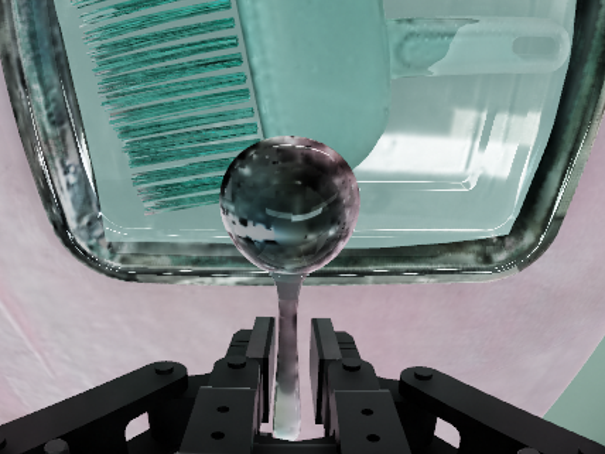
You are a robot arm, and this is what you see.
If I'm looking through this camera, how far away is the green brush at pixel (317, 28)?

Roughly 15 centimetres.

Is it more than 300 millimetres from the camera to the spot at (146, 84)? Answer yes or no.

no

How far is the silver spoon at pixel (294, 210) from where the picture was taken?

Somewhere near 12 centimetres.

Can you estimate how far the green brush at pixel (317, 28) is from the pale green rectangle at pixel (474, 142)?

Around 8 centimetres.

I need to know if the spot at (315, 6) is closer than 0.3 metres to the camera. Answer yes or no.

yes

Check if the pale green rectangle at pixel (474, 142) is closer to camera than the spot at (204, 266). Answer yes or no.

yes

